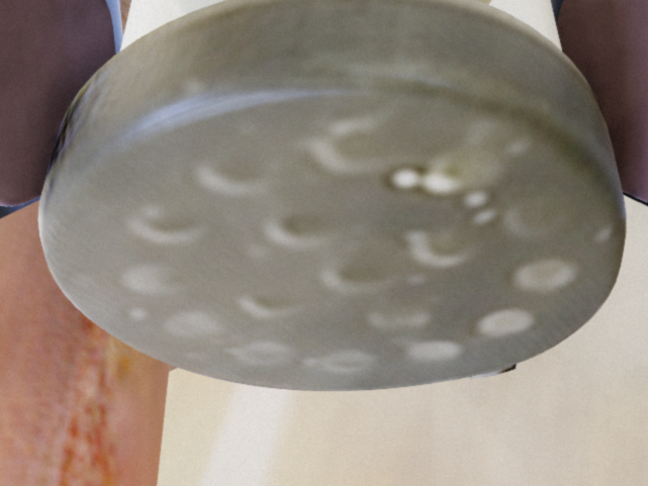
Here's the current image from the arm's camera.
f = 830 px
Let me know how far beyond the surface at [483, 109] the surface at [276, 406] sits along the viewing direction. (in metres) Return JSON.
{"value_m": 0.189}
Find the distance between the surface at [135, 419] and the camera. (in metres) Return JSON.
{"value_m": 0.165}
Who is nearer to the camera, the surface at [297, 91] or the surface at [358, 431]? Return JSON.
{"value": "surface at [297, 91]"}
Tell me how far into the scene the surface at [644, 70] sits, measured from the camera. (in metres) Return JSON.
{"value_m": 0.112}
Distance of the surface at [444, 187] from the lens in metres? Return JSON.
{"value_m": 0.093}
Tell me the distance between the surface at [297, 91] and the surface at [444, 187]. (in metres) Return JSON.
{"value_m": 0.022}
How far apart, point to point, are the surface at [276, 406] and the surface at [358, 431] in metres? Return JSON.
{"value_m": 0.047}
Checking: how far is the surface at [483, 109] from the surface at [644, 70] in metres? Return JSON.
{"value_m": 0.040}
